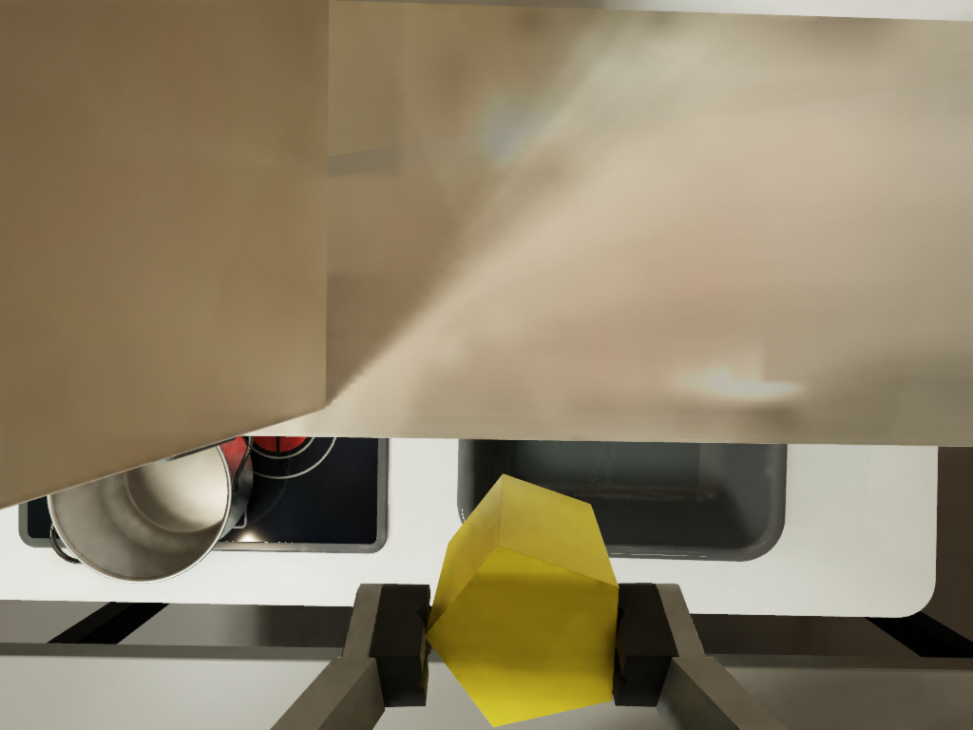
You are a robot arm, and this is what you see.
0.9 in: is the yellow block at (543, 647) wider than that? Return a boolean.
true

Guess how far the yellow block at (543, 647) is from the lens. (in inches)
4.1 in

